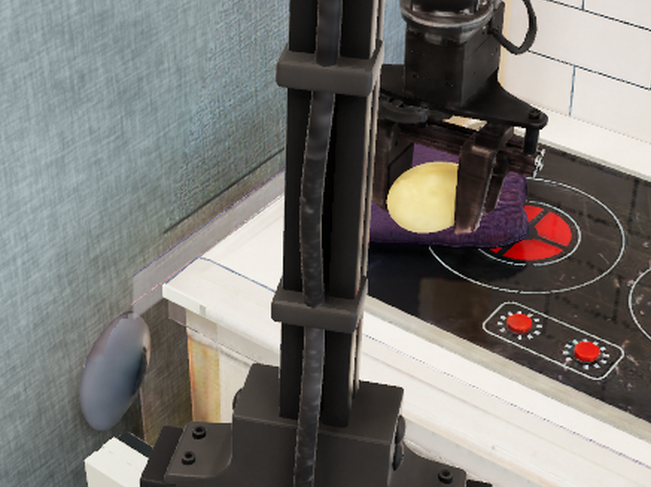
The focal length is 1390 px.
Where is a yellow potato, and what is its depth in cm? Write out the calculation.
Position in the image: (417, 198)
Opposite edges: (423, 164), (423, 232)
Size in pixels = 232 − 164 = 68 px
Physical size ≈ 3.4 cm
Distance = focal length × physical size / size in pixels = 1390 × 3.4 / 68 = 69.5 cm
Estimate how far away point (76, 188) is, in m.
0.791
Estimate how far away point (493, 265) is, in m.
0.742
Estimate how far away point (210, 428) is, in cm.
43.1
